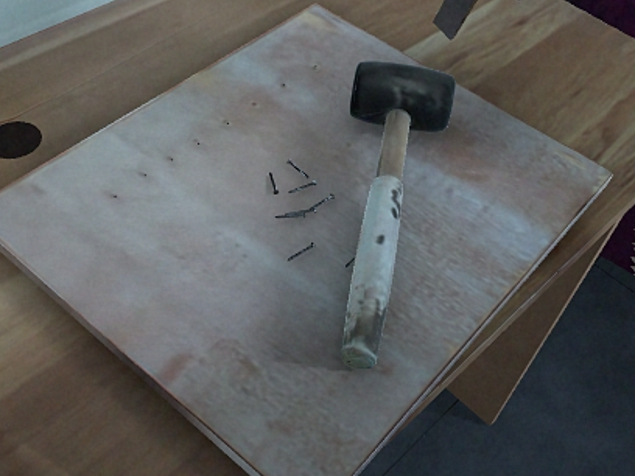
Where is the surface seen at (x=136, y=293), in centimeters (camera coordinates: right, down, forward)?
(-12.2, 3.7, 48.9)

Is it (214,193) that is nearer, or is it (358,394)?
(358,394)

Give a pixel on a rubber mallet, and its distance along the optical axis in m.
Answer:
(383, 103), 0.579 m

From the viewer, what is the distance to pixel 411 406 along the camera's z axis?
45.2 cm

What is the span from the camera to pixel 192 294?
0.492 metres

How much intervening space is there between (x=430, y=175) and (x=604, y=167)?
5.99 inches

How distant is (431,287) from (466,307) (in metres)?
0.028

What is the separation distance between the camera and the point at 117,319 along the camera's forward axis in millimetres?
475

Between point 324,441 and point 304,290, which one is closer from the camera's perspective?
point 324,441

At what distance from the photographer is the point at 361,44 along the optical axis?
0.686 metres

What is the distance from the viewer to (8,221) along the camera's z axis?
51.9cm

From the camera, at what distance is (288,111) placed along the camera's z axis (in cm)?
61.8

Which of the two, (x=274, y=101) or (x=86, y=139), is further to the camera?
(x=274, y=101)

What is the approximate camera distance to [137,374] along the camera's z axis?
0.466 m

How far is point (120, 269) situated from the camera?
0.500 metres

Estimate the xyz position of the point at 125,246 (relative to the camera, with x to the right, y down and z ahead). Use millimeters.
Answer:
(-136, 6, 513)

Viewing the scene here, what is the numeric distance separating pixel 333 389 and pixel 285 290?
0.082m
